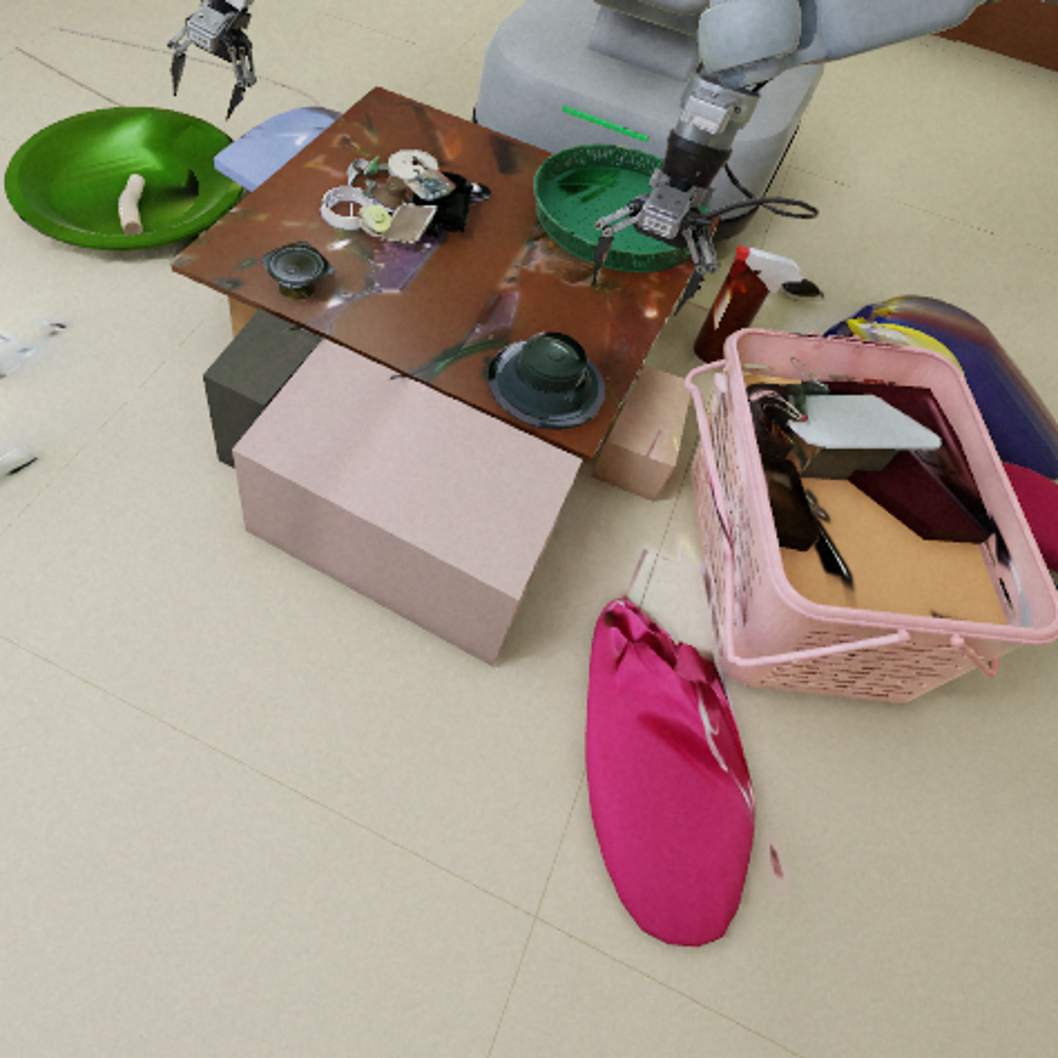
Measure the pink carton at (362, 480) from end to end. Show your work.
True size ≈ 37.7 cm
Edge pixels: (250, 427), (537, 563)
Size in the image = sqrt((537 - 250)^2 + (563 - 427)^2) = 318 px
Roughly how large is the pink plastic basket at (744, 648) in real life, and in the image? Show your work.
True size ≈ 47.0 cm
Edge pixels: (846, 337), (900, 702)
Size in the image = sqrt((900 - 846)^2 + (702 - 337)^2) = 369 px
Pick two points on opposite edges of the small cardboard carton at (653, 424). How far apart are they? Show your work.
True size ≈ 19.6 cm
Edge pixels: (624, 491), (675, 375)
Size in the image = sqrt((675 - 624)^2 + (491 - 375)^2) = 127 px
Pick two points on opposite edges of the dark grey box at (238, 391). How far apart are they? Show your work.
True size ≈ 17.9 cm
Edge pixels: (212, 430), (287, 321)
Size in the image = sqrt((287 - 212)^2 + (430 - 321)^2) = 132 px
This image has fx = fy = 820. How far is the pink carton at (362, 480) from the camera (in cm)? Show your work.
Distance = focal length * true size / size in the image = 820 * 37.7 / 318 = 97.2 cm
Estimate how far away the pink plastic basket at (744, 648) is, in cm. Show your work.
Distance = focal length * true size / size in the image = 820 * 47.0 / 369 = 104.4 cm
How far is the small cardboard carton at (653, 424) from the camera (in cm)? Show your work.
Distance = focal length * true size / size in the image = 820 * 19.6 / 127 = 126.6 cm
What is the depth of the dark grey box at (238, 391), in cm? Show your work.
Distance = focal length * true size / size in the image = 820 * 17.9 / 132 = 111.2 cm
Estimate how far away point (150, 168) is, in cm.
155.7
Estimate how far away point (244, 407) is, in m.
1.039
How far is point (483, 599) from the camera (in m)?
0.922
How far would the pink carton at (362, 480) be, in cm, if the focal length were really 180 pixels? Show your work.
Distance = focal length * true size / size in the image = 180 * 37.7 / 318 = 21.3 cm
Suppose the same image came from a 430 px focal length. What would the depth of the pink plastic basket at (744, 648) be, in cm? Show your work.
Distance = focal length * true size / size in the image = 430 * 47.0 / 369 = 54.8 cm
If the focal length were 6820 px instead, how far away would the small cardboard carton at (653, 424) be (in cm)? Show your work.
Distance = focal length * true size / size in the image = 6820 * 19.6 / 127 = 1052.5 cm
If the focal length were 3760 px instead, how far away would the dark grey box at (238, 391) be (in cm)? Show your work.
Distance = focal length * true size / size in the image = 3760 * 17.9 / 132 = 509.9 cm
